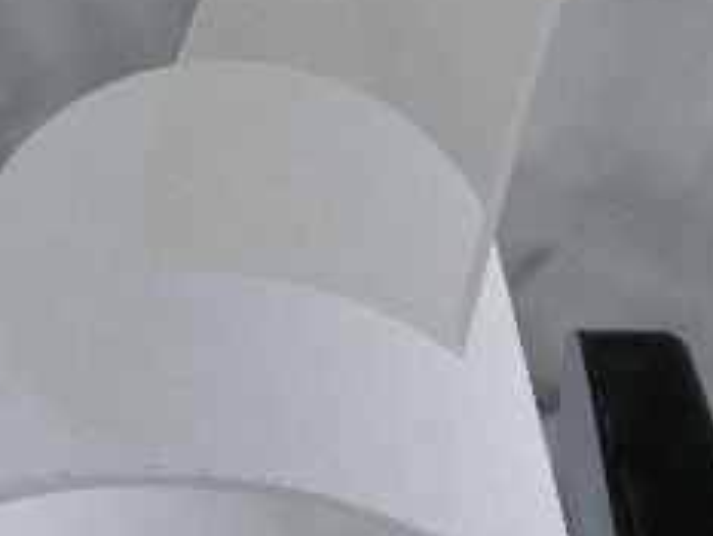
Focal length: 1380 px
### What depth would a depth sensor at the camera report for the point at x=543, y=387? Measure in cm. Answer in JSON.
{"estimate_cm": 13}

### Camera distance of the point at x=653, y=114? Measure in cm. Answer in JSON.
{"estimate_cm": 11}

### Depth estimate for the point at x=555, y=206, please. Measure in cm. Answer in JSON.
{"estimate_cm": 12}

